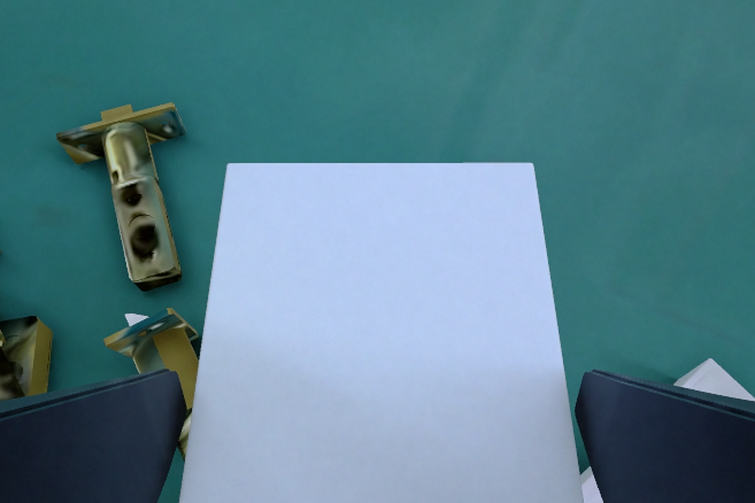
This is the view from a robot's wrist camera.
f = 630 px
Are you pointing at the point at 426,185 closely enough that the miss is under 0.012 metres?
No
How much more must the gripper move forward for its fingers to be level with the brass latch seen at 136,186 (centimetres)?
Something like 17.5 centimetres.
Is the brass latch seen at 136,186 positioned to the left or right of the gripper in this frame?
Left, judging by the image.
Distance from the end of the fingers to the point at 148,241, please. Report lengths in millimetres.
Around 199 millimetres to the point at 148,241.
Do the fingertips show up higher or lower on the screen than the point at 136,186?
The fingertips are lower in the camera image.
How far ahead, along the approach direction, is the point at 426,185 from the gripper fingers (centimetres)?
4.1 centimetres.
